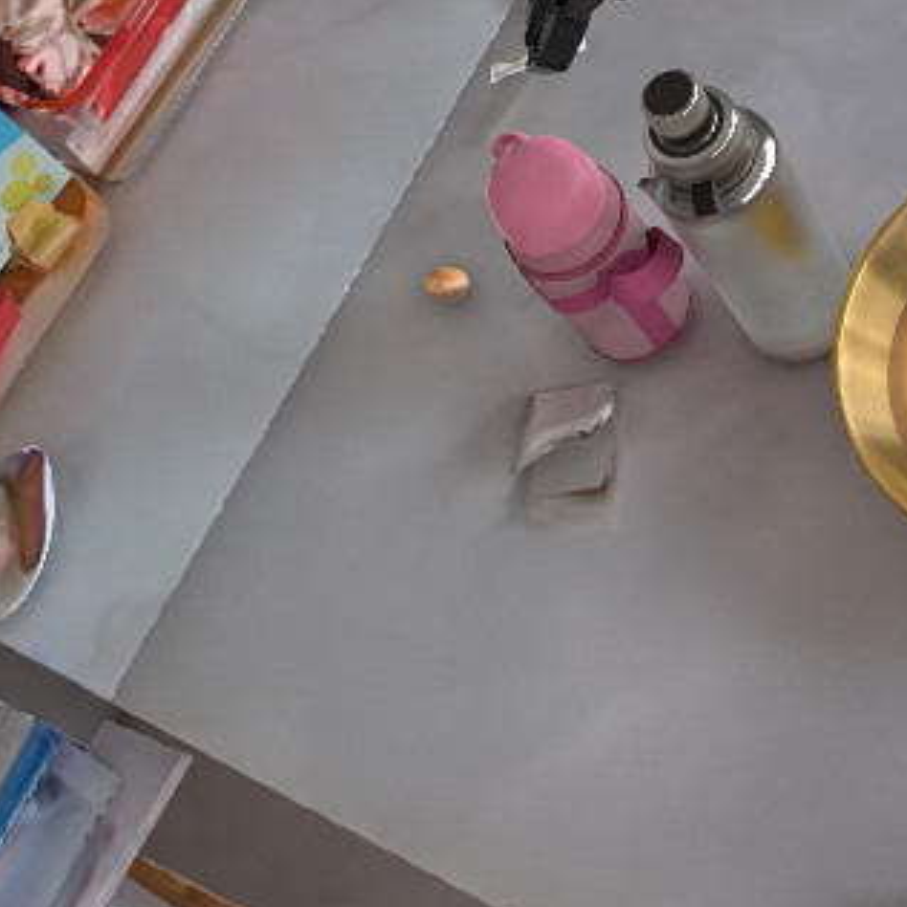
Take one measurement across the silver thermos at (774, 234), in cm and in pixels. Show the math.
Real span ≈ 8.6 cm
Opposite edges: (709, 280), (814, 206)
Span in pixels = √((814 - 709)² + (280 - 206)²) = 128 px
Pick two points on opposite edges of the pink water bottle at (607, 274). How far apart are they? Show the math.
Real span ≈ 9.0 cm
Opposite edges: (565, 316), (658, 226)
Span in pixels = √((658 - 565)² + (316 - 226)²) = 129 px
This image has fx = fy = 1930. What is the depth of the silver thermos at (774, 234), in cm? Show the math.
Depth = focal length × real span / span in pixels = 1930 × 8.6 / 128 = 129.7 cm
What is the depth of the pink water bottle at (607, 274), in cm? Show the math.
Depth = focal length × real span / span in pixels = 1930 × 9.0 / 129 = 134.7 cm
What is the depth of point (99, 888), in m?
1.493
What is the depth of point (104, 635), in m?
1.479
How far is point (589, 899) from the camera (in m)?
1.260
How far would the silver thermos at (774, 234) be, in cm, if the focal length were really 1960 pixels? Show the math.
Depth = focal length × real span / span in pixels = 1960 × 8.6 / 128 = 131.7 cm
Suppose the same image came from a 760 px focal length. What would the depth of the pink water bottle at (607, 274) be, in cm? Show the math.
Depth = focal length × real span / span in pixels = 760 × 9.0 / 129 = 53.0 cm
